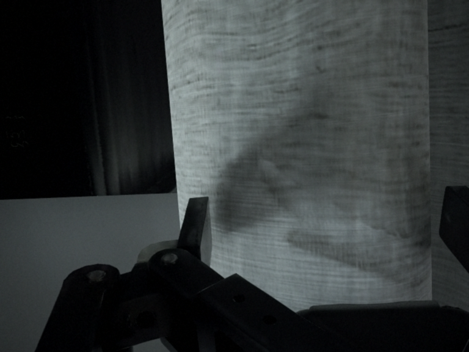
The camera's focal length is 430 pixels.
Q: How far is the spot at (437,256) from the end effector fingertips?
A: 11.0 cm
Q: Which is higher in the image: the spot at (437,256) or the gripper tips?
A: the gripper tips
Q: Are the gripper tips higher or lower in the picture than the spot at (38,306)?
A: higher
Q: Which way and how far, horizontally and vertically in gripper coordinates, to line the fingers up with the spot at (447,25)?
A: right by 7.1 cm, up by 6.1 cm
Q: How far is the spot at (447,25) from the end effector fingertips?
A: 11.7 cm
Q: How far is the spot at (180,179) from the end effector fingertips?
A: 6.1 cm
